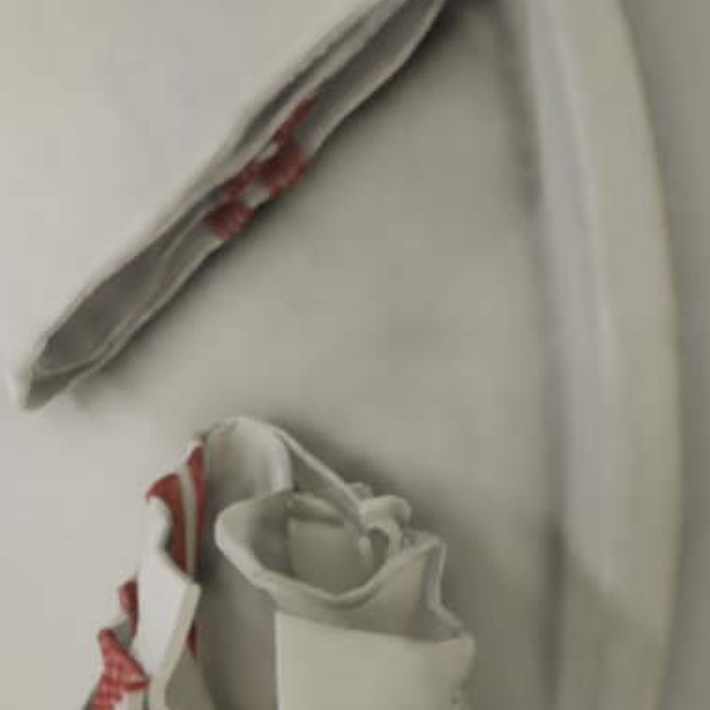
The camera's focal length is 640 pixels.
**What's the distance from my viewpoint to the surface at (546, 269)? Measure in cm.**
The range from the camera to the surface at (546, 269) is 11.6 cm.

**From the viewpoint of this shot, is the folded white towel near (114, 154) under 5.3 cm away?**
no

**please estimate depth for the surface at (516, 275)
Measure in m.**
The surface at (516, 275) lies at roughly 0.120 m from the camera.

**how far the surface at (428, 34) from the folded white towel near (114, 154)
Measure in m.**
The surface at (428, 34) and the folded white towel near (114, 154) sit about 0.070 m from each other.

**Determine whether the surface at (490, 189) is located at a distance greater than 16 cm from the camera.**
no

